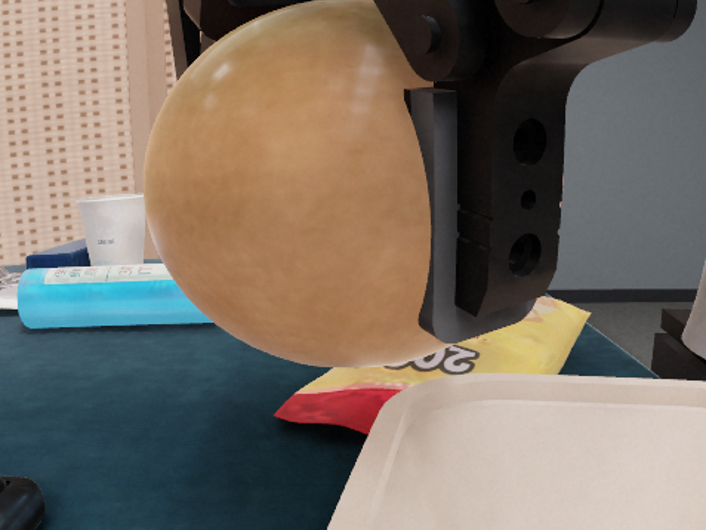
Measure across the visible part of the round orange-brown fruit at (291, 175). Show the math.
Physical span ≈ 5.7 cm
Endpoints: (278, 10), (306, 363)
Span in pixels = sqrt((306 - 278)^2 + (363 - 10)^2) = 354 px
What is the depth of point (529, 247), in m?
0.09
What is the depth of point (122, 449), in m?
0.28
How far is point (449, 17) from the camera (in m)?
0.07
